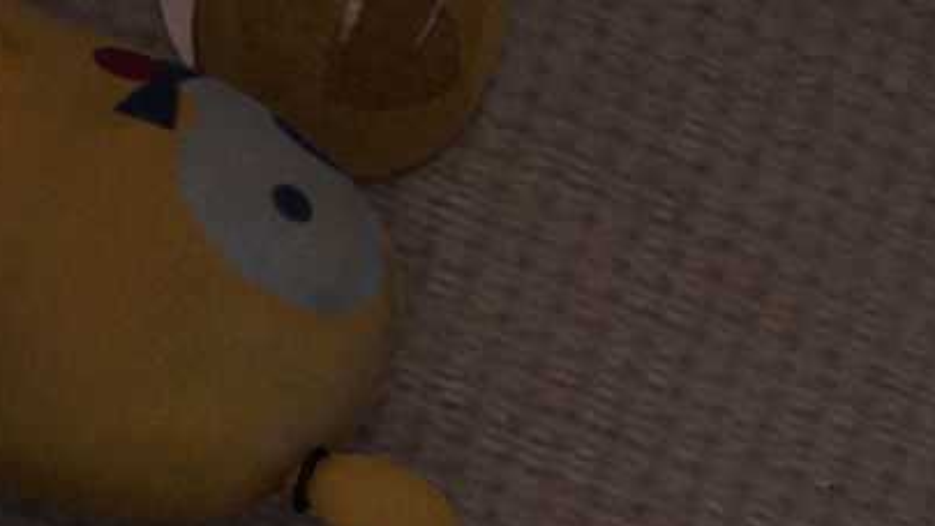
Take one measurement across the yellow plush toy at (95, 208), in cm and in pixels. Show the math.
Real size ≈ 10.0 cm
Opposite edges: (10, 491), (144, 50)
Size in the image = √((144 - 10)² + (491 - 50)²) = 461 px
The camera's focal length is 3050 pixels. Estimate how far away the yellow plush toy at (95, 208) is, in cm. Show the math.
Distance from the camera = focal length × real size / size in the image = 3050 × 10.0 / 461 = 66.2 cm
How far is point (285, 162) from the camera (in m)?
0.649
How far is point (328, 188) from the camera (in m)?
0.653
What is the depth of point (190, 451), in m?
0.626
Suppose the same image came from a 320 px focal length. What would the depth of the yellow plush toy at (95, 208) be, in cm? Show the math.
Distance from the camera = focal length × real size / size in the image = 320 × 10.0 / 461 = 6.9 cm
